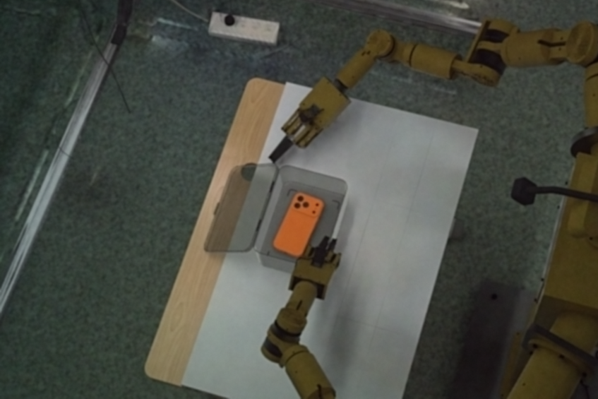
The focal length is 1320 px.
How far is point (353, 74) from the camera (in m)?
3.146
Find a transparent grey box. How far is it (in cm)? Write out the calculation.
Position in the image: (247, 199)
Edge pixels: (264, 266), (290, 165)
Span in pixels = sqrt((290 - 264)^2 + (266 - 165)^2) = 104 px
True span: about 24.6 cm
Depth = focal length * true span / span in pixels = 1320 * 24.6 / 104 = 312.2 cm
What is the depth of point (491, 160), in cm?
391.3
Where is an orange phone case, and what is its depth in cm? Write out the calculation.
Position in the image: (291, 244)
Edge pixels: (285, 253), (311, 196)
Span in pixels = sqrt((311 - 285)^2 + (253 - 196)^2) = 63 px
True span: about 15.3 cm
Depth = focal length * true span / span in pixels = 1320 * 15.3 / 63 = 320.6 cm
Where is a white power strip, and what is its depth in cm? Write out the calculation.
Position in the image: (250, 34)
Edge pixels: (210, 23), (278, 35)
Span in pixels = sqrt((278 - 210)^2 + (35 - 23)^2) = 69 px
True span: about 21.6 cm
Depth = focal length * true span / span in pixels = 1320 * 21.6 / 69 = 413.2 cm
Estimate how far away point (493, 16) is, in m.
4.096
